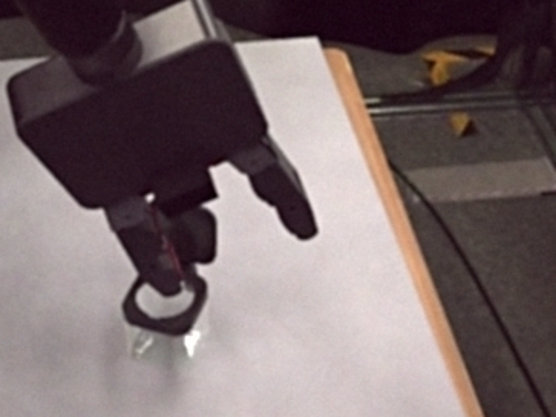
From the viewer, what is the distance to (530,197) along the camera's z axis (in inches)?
84.88

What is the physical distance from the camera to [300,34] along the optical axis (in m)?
2.57

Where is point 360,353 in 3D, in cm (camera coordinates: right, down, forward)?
(8.8, 15.3, 101.9)

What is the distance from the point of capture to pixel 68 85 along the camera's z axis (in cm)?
60.7

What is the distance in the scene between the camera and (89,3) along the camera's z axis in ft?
1.78

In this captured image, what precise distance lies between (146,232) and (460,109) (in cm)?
171.6

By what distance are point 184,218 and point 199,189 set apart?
0.30 m

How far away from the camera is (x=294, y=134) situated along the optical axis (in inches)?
50.49

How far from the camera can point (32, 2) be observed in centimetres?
52.9

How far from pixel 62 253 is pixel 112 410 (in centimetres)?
23.0

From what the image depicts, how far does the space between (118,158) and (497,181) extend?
5.405 ft

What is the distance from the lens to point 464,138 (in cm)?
230.0

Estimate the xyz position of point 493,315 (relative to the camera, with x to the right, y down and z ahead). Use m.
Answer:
(0.425, 0.209, 1.888)

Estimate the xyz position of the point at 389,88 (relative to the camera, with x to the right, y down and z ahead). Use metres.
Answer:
(0.279, -0.298, 2.438)

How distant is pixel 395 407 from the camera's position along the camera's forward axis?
0.97m

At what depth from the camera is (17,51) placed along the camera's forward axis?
2.52 m
